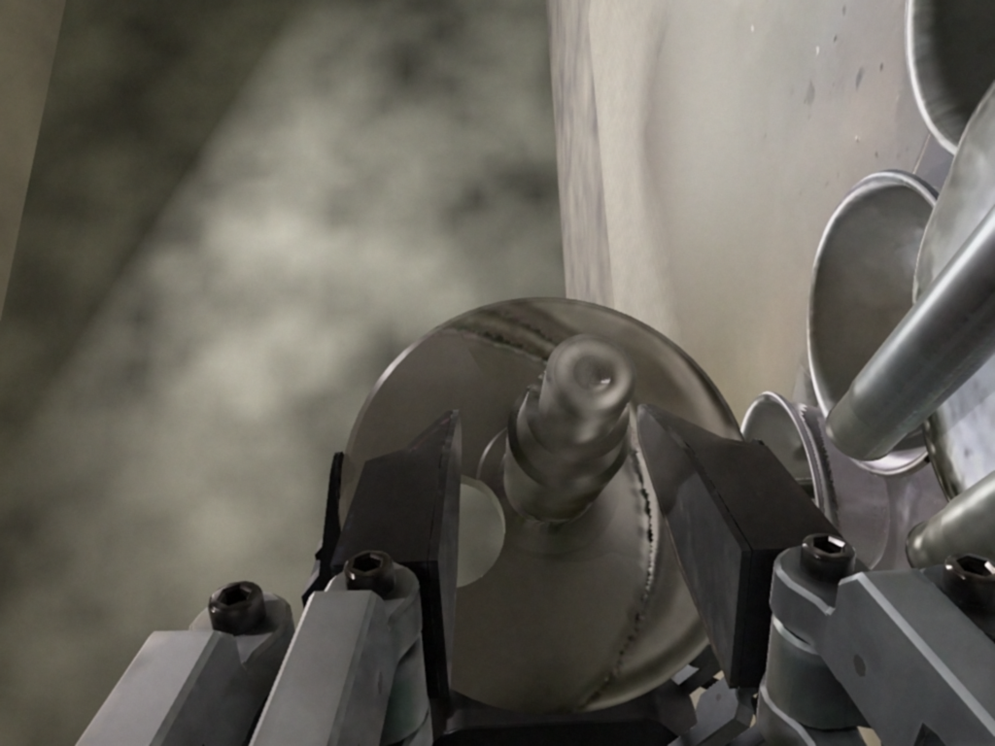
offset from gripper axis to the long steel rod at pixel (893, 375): 10.8 centimeters right; 1.6 centimeters down
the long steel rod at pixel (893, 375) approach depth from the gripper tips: 6.7 centimeters
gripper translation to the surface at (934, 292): 10.6 centimeters right; 1.2 centimeters up; 5.4 centimeters forward
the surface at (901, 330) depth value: 20.6 centimeters
